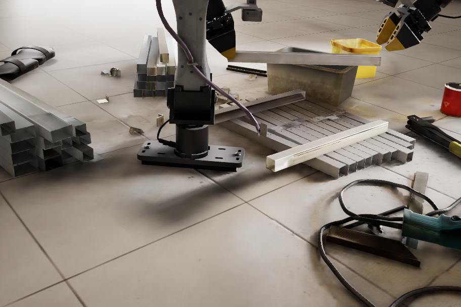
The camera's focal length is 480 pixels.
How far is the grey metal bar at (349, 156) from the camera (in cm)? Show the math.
Actual size ≈ 5.9 cm
Edge pixels: (341, 148), (362, 168)
Apparent size = √((362 - 341)² + (168 - 148)²) = 29 px
Distance = focal length × actual size / apparent size = 480 × 5.9 / 29 = 97.7 cm
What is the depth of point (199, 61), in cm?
82.2
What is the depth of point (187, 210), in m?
0.763
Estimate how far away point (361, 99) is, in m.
1.339
